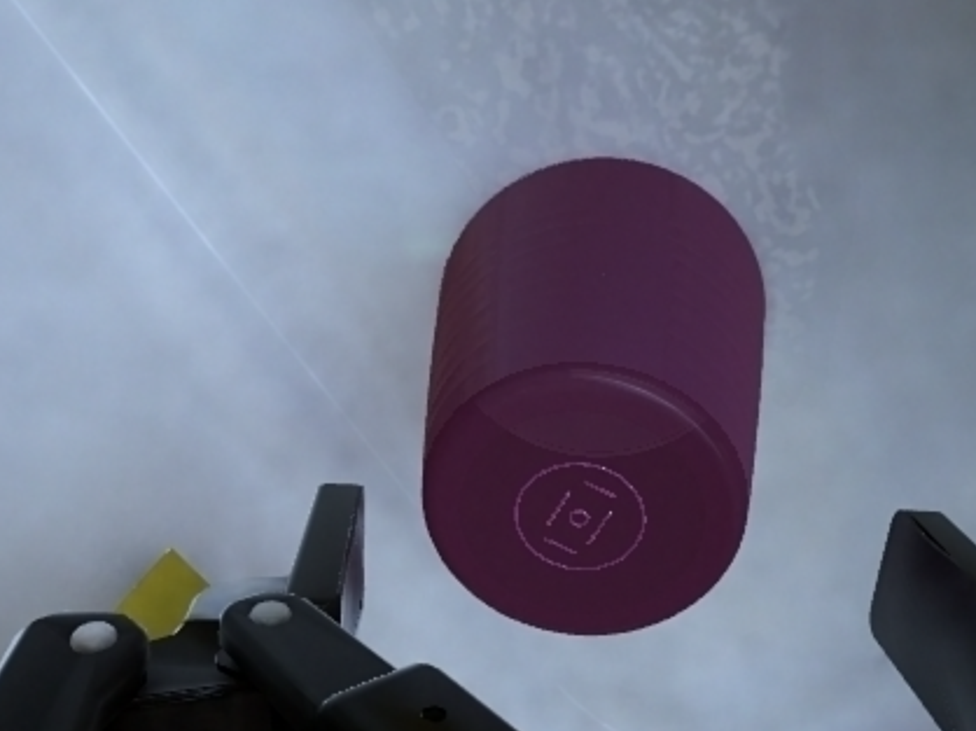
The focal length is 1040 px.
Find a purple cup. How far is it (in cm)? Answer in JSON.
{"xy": [598, 393], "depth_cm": 16.5}
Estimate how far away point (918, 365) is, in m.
0.239
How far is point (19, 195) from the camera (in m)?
0.220
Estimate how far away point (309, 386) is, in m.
0.261
